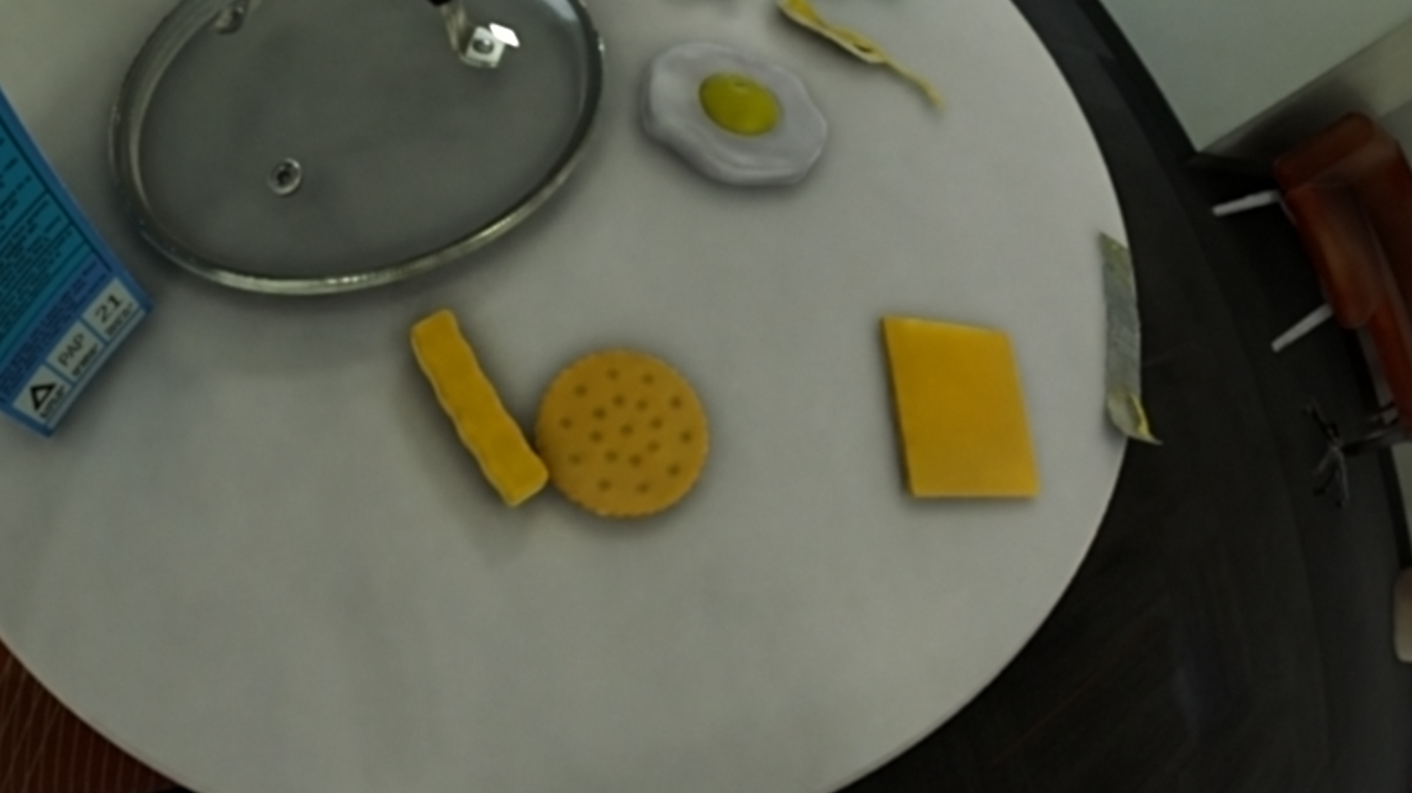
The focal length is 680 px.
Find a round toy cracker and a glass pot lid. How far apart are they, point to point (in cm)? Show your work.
Round toy cracker: at (642, 437), depth ≈ 18.1 cm
Glass pot lid: at (337, 140), depth ≈ 14.6 cm
Difference in the image plane ≈ 11.4 cm
Depth difference = 18.1 − 14.6 = 3.5 cm
Total distance = √(difference in the image plane² + depth difference²) = √(11.4² + 3.5²) = 11.9 cm
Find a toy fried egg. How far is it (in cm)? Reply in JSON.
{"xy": [755, 130], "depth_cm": 21.9}
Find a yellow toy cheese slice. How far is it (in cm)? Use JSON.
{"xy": [984, 405], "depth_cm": 23.5}
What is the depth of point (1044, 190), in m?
0.297
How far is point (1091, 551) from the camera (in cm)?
126.5
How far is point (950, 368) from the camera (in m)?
0.233
